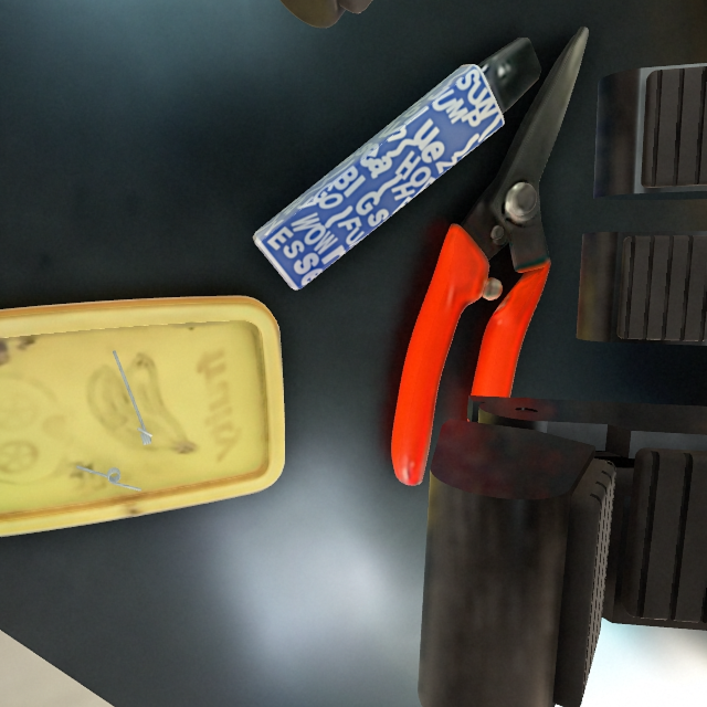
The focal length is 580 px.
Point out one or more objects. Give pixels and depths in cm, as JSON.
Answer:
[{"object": "red handled shears", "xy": [455, 286], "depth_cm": 20.2}, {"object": "blue patterned vape pen", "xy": [304, 224], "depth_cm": 17.8}]

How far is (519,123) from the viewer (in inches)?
7.96

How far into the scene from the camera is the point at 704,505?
6.7 cm

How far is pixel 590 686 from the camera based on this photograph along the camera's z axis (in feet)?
1.212

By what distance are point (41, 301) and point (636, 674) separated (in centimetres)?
41.9

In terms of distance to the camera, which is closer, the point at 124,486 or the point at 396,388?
the point at 124,486

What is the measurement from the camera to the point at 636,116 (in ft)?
0.357

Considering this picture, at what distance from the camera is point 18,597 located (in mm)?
209

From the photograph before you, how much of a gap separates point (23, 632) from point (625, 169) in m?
0.247

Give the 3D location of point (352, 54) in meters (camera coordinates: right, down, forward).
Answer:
(0.000, -0.091, 0.175)

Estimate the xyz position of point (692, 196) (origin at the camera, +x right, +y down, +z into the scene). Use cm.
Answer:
(6.9, -3.2, 11.8)

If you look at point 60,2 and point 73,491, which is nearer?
point 60,2

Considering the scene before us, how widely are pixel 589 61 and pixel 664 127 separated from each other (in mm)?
116

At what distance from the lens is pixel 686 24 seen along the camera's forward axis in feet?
0.685

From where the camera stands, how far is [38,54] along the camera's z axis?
5.91 inches

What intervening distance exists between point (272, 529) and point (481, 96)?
0.177 metres

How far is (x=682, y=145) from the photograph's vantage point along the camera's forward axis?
0.106 meters

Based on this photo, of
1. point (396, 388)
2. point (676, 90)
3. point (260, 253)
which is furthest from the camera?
point (396, 388)
